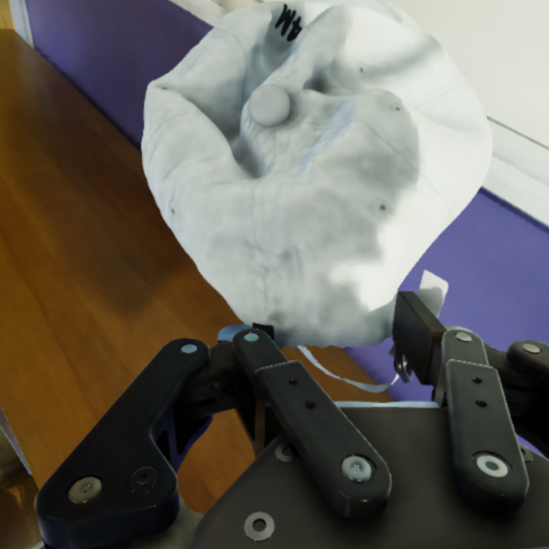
- The white hat at (345, 134) or the point at (143, 460): which one is farther away from the camera?
- The white hat at (345, 134)
- The point at (310, 312): more than 28 centimetres from the lens or not?
- No
- Say which is more distant from the camera: the point at (543, 386) or the point at (449, 279).
- The point at (449, 279)
- Tell me the distance from the camera to the point at (62, 175). Round it.
- 72 centimetres
- Can you tell me whether the point at (286, 20) or the point at (346, 224) is closer to the camera?
- The point at (346, 224)
- What's the straight distance from the point at (143, 460) over to the white hat at (345, 134)? Round it.
- 11 centimetres
- Kindly provide the distance between the point at (346, 224) and the point at (62, 175). Round it.
- 74 centimetres
